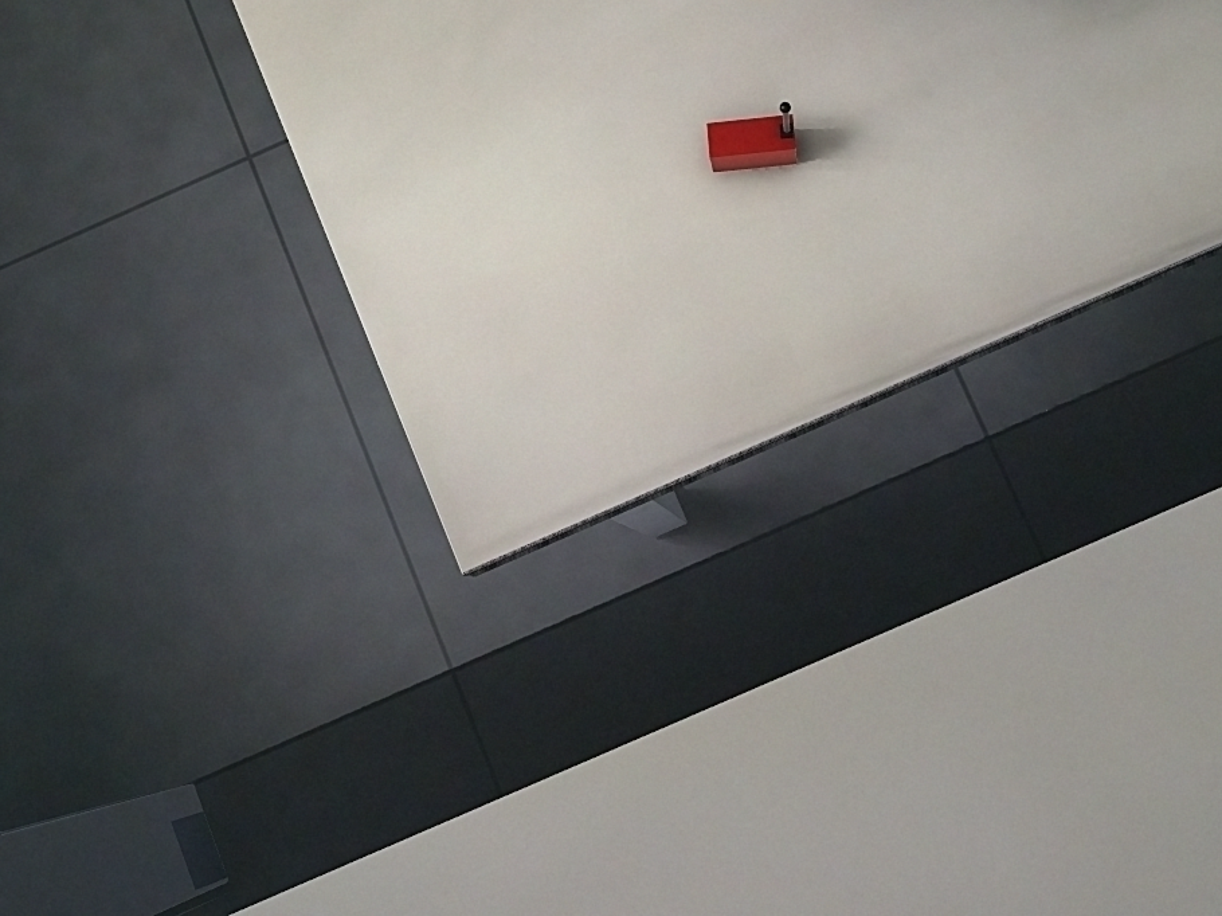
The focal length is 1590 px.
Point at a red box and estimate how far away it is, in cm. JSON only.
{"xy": [744, 144], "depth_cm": 87.9}
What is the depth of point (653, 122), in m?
0.92
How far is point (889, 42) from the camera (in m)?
0.91
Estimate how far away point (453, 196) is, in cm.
92.2
